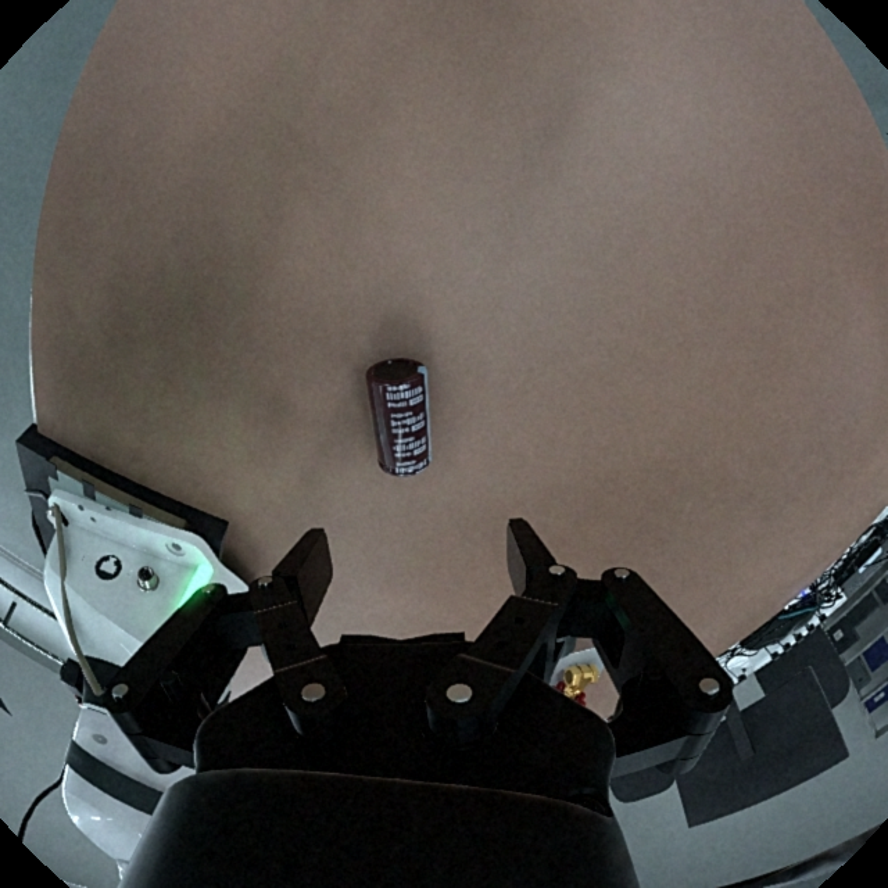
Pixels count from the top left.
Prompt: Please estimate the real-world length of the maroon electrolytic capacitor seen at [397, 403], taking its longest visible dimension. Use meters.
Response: 0.067 m.

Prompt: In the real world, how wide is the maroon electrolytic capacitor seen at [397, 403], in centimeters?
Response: 3.0 cm.

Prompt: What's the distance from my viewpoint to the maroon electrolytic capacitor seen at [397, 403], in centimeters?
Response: 19.9 cm.

